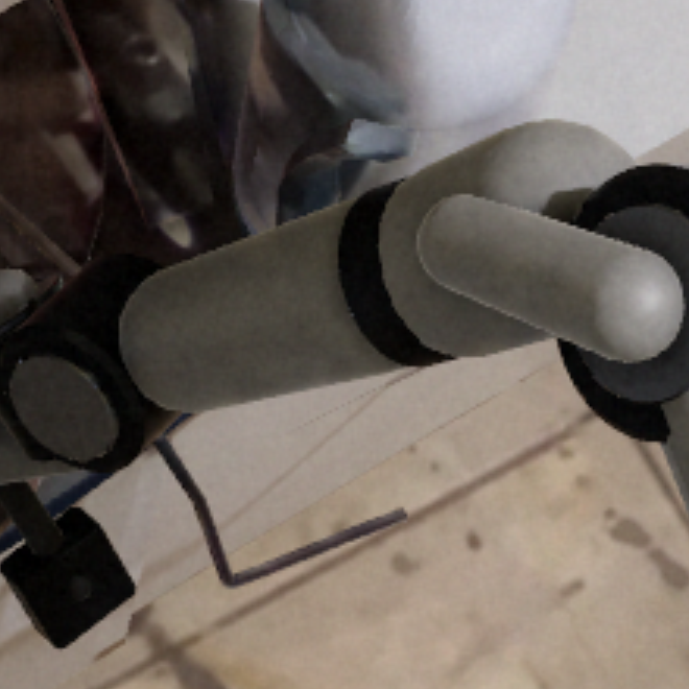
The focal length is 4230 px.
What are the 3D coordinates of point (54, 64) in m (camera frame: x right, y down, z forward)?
(-0.124, -0.120, 1.813)

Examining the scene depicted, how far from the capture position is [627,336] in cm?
130.8

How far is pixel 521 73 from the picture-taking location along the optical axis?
64.88 inches

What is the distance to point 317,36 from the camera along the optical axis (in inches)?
64.65

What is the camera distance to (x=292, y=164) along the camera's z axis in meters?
1.712

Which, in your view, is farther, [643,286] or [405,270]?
[405,270]

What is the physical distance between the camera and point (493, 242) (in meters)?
1.348

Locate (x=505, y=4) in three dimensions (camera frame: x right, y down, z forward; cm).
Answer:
(6.3, -13.2, 164.6)

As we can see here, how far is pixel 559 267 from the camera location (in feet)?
4.343

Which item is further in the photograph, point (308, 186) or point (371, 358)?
point (308, 186)

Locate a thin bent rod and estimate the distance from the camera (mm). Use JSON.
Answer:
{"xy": [211, 540], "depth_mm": 1873}

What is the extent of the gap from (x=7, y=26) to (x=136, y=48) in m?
0.063

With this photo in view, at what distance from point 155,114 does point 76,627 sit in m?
0.256

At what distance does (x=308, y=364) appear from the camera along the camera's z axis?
1.453 m

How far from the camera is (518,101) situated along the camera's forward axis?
5.442 ft

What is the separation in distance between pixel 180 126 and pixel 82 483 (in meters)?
0.163

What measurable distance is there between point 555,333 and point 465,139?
1.137 ft
